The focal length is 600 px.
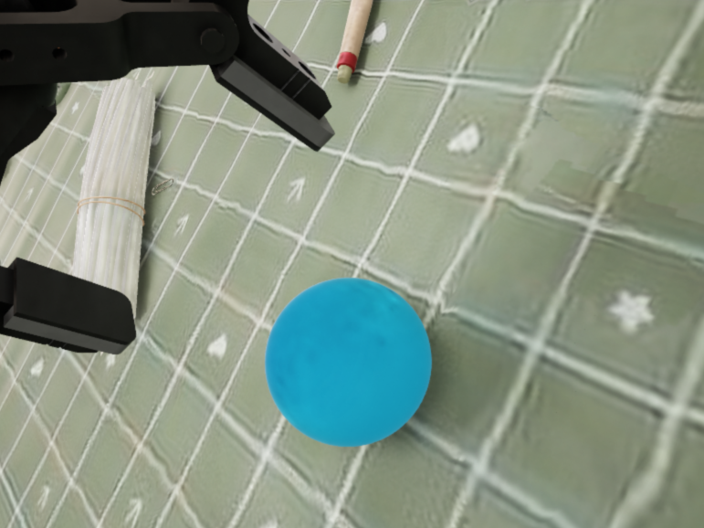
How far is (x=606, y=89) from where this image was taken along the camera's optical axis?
0.767ft

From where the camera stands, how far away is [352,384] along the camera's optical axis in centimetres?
19.9

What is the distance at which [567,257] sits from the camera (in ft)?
0.725

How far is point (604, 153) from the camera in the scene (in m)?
0.225

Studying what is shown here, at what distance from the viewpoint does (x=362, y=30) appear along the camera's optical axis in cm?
34.0

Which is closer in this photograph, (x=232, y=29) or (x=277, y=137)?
(x=232, y=29)

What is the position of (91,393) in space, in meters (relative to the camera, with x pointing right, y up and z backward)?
(-0.172, -0.085, -0.401)

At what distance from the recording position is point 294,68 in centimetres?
14.7

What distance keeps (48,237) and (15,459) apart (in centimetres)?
19.6

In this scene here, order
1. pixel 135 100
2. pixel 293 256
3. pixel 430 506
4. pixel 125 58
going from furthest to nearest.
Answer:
pixel 135 100
pixel 293 256
pixel 430 506
pixel 125 58

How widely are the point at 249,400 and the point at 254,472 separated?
0.035 m

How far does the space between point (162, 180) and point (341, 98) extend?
16.9 cm

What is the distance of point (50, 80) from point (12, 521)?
15.72 inches

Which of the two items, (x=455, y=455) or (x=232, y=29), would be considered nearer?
(x=232, y=29)

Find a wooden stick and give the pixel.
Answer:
(352, 32)

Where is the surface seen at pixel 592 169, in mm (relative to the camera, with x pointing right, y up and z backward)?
(92, 36, -226)

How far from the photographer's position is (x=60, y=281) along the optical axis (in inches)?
7.26

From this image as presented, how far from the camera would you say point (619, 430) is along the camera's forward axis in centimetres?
19.1
